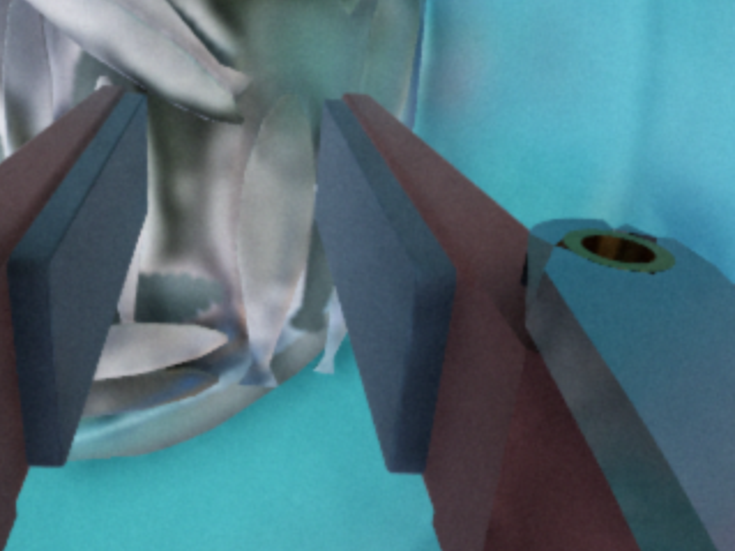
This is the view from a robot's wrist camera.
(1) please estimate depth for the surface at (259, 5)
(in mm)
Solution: 158 millimetres
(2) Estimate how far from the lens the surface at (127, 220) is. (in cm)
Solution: 8.4 centimetres
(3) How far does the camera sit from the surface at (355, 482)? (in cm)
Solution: 17.7 centimetres
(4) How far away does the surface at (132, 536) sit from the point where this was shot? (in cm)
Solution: 18.9 centimetres
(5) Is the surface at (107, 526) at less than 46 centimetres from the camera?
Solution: yes
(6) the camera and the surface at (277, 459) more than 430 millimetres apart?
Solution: no
